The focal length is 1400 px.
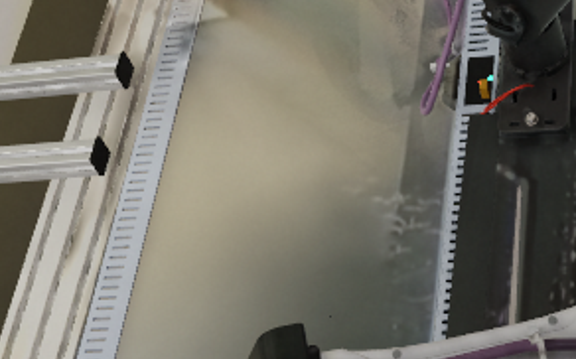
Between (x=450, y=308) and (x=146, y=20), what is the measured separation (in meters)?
0.58

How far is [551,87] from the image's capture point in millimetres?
1379

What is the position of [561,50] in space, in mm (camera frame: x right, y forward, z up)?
(273, 1381, 129)

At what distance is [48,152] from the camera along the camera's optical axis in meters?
1.55

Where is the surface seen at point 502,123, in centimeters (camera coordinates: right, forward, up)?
(21.2, 137.2, 5.5)

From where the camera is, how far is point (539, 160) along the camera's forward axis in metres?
1.36

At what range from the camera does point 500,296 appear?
4.199 feet

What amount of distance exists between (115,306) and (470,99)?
416 millimetres

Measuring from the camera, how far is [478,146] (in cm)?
139.0

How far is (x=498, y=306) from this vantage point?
1.27 meters

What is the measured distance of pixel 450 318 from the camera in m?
1.28

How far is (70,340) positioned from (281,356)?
27.27 inches

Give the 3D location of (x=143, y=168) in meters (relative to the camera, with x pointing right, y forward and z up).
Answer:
(-0.155, 1.512, 0.012)

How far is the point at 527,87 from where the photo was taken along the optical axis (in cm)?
138.9

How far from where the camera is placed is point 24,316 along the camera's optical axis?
56.92 inches
